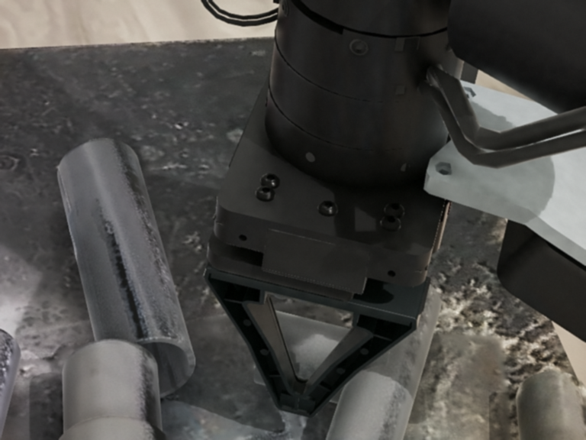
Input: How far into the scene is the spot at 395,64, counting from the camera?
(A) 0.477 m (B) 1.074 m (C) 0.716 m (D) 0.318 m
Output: (A) 0.477 m
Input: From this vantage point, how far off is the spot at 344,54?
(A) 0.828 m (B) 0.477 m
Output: (B) 0.477 m
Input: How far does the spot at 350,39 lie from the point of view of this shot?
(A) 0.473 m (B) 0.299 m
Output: (A) 0.473 m
